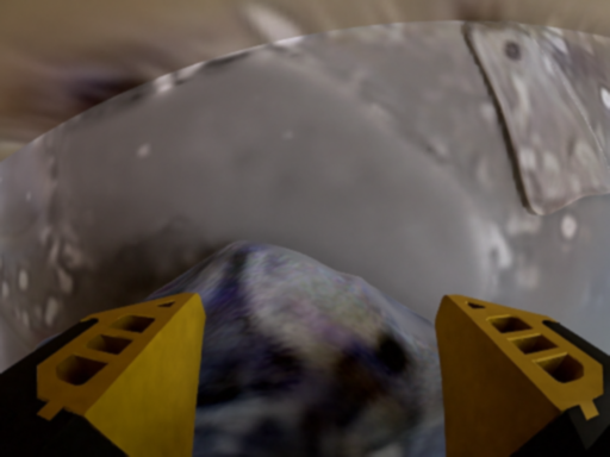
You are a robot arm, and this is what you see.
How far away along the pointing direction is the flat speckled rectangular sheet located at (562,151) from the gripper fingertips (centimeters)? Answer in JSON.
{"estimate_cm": 9.5}
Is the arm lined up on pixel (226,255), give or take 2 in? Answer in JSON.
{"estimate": true}
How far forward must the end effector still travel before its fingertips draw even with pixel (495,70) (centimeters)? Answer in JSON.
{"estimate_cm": 12.5}
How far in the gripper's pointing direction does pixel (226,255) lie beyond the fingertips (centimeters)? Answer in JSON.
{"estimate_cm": 3.2}
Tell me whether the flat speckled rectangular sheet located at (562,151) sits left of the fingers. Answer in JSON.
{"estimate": false}
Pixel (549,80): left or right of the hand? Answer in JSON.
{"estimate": "right"}
